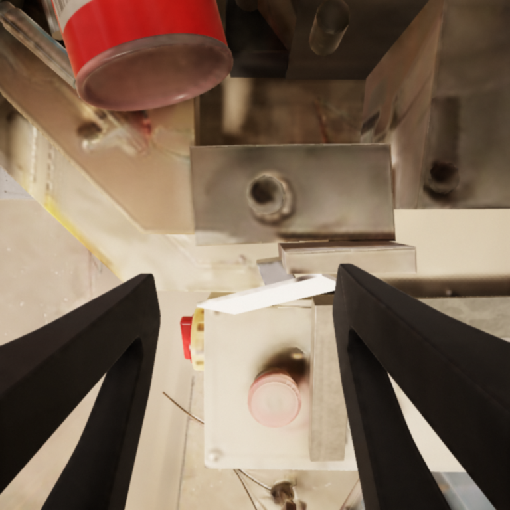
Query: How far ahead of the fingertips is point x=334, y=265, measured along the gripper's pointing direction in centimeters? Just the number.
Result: 5.7
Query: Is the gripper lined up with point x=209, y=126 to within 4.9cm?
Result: yes
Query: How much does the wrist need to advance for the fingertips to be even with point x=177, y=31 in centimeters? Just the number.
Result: 8.5
